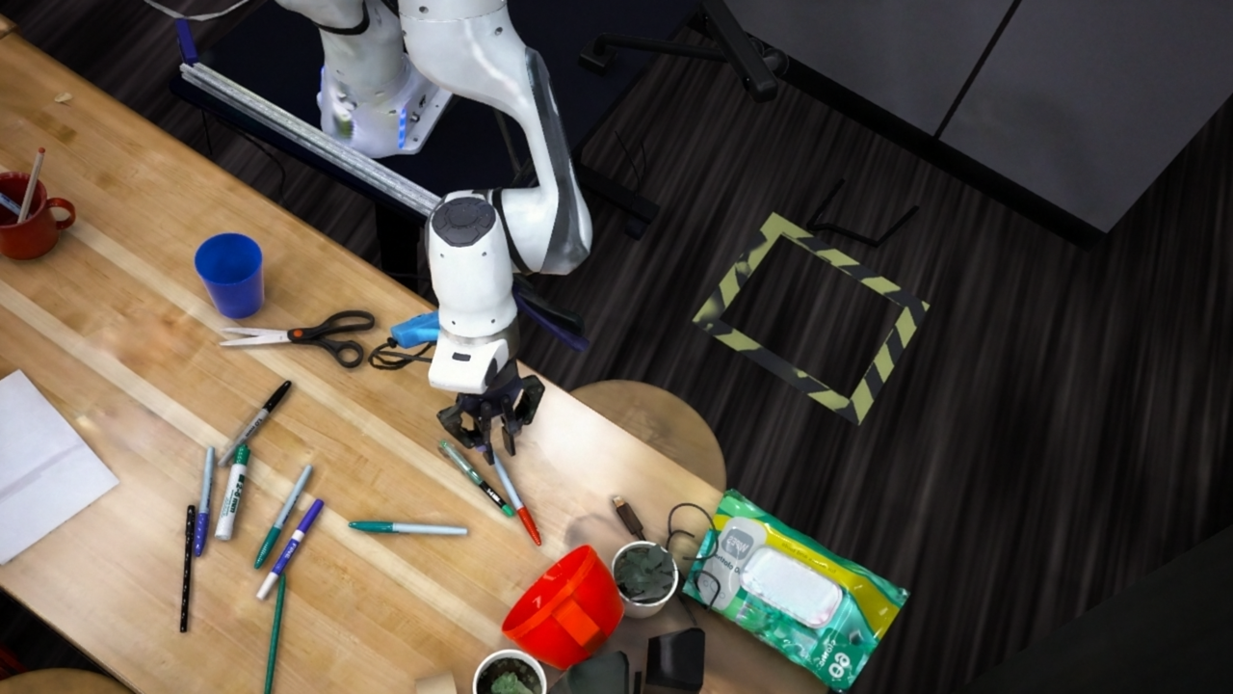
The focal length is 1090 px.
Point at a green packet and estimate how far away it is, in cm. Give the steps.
Location: (783, 577)
Opposite edges: (760, 640), (817, 542)
Span in pixels = √((817 - 760)² + (640 - 542)²) = 113 px
Real span ≈ 14.3 cm
Depth = focal length · real span / span in pixels = 1090 · 14.3 / 113 = 137.9 cm
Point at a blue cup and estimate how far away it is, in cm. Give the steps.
Location: (242, 295)
Opposite edges: (216, 235), (255, 313)
Span in pixels = √((255 - 216)² + (313 - 235)²) = 87 px
Real span ≈ 11.3 cm
Depth = focal length · real span / span in pixels = 1090 · 11.3 / 87 = 141.6 cm
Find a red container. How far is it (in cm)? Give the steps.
Location: (564, 603)
Opposite edges: (527, 653), (610, 571)
Span in pixels = √((610 - 527)² + (653 - 571)²) = 117 px
Real span ≈ 12.7 cm
Depth = focal length · real span / span in pixels = 1090 · 12.7 / 117 = 118.3 cm
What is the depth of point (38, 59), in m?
1.622
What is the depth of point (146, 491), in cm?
130.6
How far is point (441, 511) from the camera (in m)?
1.347
